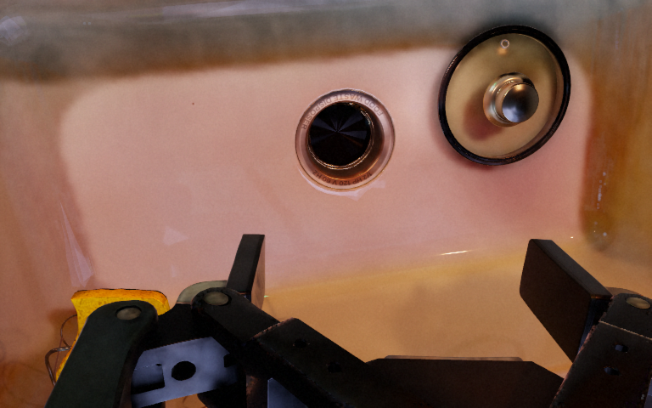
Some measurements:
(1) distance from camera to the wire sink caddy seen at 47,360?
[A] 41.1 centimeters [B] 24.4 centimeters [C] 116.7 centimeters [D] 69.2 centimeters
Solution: A
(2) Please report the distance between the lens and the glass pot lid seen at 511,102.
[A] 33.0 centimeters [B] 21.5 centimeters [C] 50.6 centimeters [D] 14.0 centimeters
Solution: C
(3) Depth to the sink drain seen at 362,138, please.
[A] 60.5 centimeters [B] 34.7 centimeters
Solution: A
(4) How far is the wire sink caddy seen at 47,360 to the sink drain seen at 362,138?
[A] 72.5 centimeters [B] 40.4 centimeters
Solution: B
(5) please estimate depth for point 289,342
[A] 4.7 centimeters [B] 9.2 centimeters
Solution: B
